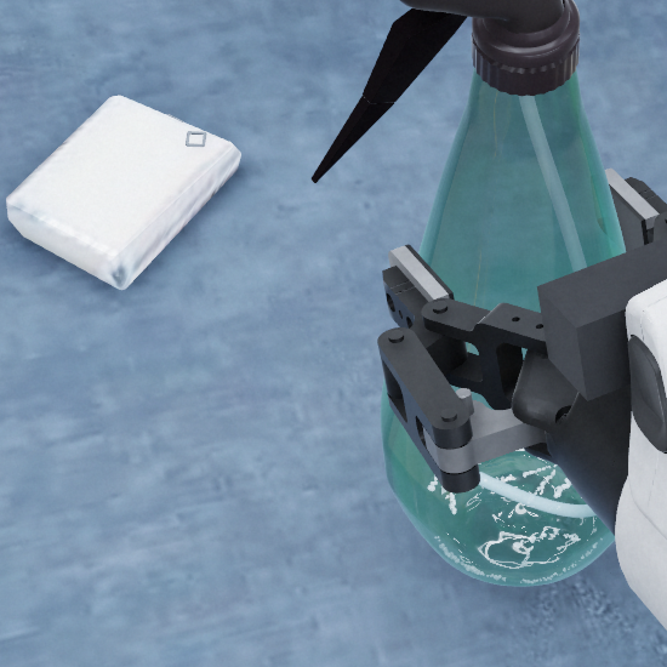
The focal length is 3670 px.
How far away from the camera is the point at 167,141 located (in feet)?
4.625

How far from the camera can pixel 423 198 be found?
1.415m

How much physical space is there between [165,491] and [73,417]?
1.92 inches

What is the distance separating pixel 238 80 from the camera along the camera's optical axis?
1.455 metres

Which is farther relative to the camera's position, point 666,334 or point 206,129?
point 206,129

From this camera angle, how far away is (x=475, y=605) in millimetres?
1301

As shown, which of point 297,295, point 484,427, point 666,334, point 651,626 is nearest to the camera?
point 666,334

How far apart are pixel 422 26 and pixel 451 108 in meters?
0.383

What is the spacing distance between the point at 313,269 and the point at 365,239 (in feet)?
0.081

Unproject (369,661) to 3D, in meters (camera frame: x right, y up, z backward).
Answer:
(0.013, -0.115, -1.288)

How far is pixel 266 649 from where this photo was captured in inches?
50.87

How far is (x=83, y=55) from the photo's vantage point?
1.465m

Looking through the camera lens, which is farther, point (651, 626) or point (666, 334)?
point (651, 626)

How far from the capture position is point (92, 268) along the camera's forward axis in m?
1.390

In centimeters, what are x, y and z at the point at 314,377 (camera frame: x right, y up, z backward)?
(-0.7, -1.6, -136.4)

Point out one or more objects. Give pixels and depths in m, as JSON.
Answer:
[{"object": "white box", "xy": [103, 211], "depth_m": 1.390}]

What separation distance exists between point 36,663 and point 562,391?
0.907 feet

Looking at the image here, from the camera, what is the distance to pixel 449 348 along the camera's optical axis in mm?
1144
